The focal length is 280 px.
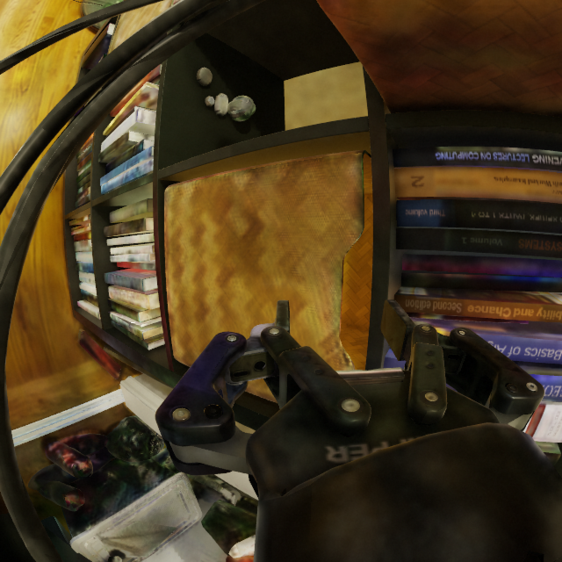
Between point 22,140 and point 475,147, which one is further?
point 22,140

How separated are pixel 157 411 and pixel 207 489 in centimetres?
163.5

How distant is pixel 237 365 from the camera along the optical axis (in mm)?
114

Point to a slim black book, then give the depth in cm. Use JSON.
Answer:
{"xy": [519, 162], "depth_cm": 16.5}

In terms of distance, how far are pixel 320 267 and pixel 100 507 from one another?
125.0 cm

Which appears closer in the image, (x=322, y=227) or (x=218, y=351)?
(x=218, y=351)

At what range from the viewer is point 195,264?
0.38 m

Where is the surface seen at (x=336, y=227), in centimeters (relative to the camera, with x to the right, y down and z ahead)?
(5.4, -5.1, 26.2)

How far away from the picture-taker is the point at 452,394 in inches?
3.07

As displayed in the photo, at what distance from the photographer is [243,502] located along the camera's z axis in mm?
788

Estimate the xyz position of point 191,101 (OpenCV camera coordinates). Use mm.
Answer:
(-166, -334, 425)

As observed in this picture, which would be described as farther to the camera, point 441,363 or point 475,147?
point 475,147

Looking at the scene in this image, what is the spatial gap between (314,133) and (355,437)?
0.26m

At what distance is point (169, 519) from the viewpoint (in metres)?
0.85

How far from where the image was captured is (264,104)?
1.964 feet

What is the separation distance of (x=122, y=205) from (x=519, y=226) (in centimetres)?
83.0

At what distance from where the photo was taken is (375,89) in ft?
0.67

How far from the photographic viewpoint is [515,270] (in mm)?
217

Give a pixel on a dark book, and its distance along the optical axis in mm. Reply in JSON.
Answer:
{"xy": [506, 246], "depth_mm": 190}
